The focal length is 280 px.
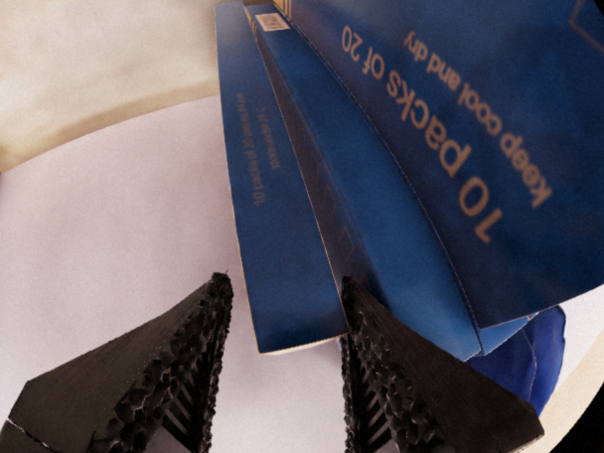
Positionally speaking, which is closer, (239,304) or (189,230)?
(239,304)

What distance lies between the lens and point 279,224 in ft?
0.291

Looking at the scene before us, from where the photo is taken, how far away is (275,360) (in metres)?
0.158

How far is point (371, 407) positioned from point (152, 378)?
0.057m

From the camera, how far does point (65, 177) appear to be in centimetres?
21.1

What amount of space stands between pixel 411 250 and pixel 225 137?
0.083 meters

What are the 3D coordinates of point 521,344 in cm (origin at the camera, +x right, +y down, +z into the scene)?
(13.9, 7.7, 12.6)

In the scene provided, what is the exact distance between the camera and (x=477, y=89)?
5.4 cm

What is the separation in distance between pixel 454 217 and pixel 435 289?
2.4 cm

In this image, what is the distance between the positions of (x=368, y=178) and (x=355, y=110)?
39 mm

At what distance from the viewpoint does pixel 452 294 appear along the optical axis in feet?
0.263

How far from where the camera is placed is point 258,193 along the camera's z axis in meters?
0.094

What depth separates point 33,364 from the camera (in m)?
0.129

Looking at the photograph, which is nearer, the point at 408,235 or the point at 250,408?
the point at 408,235

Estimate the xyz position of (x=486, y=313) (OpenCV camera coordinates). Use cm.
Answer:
(5.7, 2.8, 7.0)

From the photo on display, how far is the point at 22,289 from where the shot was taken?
0.507ft

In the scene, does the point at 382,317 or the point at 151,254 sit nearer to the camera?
the point at 382,317
